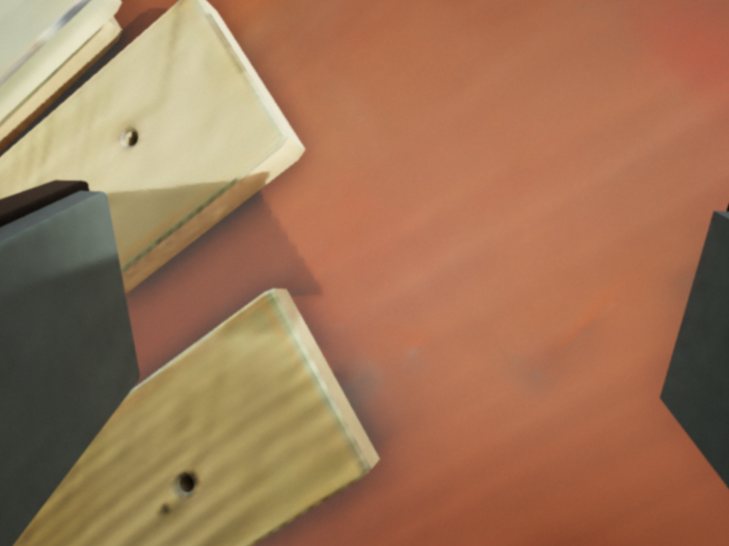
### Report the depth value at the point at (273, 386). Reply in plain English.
Maybe 11.8 cm.

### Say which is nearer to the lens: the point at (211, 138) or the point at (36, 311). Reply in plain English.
the point at (36, 311)

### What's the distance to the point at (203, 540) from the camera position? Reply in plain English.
I'd say 12.1 cm.

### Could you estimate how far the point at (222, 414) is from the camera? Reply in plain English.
I'd say 12.1 cm.

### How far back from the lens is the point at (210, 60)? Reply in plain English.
13.1 cm.

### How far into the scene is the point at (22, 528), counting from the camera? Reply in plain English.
Its depth is about 5.3 cm.

